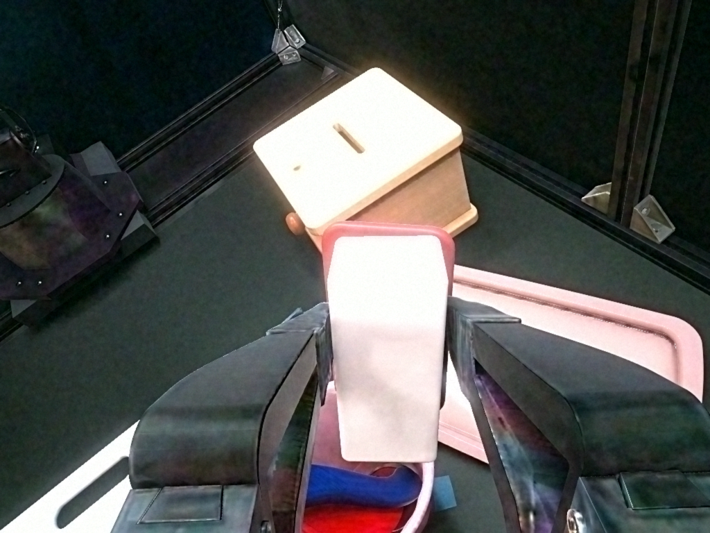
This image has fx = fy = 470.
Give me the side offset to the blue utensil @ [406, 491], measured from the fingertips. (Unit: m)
Right by 0.025 m
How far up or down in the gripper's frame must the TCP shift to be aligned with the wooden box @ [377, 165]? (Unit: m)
Down by 0.033 m
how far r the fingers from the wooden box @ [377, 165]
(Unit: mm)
258 mm
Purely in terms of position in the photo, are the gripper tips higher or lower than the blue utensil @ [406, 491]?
Higher
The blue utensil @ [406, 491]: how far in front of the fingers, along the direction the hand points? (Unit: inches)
3.2 in
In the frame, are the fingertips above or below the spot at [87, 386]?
Above
